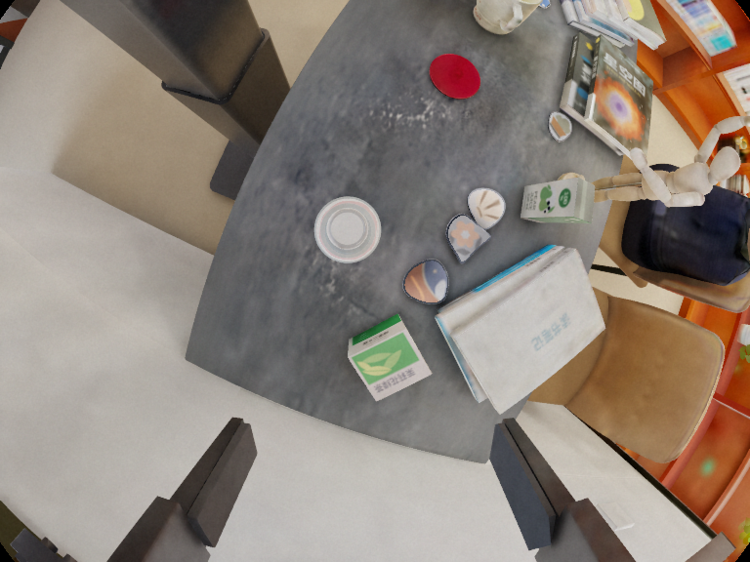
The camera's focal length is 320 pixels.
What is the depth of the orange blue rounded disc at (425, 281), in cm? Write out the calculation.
Actual size ≈ 7.0 cm
Edge pixels: (402, 281), (448, 281)
Size in pixels = 448 - 402 = 46 px
Distance from the camera = focal length × actual size / size in pixels = 320 × 7.0 / 46 = 48.7 cm
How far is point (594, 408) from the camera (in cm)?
76.1
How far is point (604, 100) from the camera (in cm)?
39.8
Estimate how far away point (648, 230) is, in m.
0.648
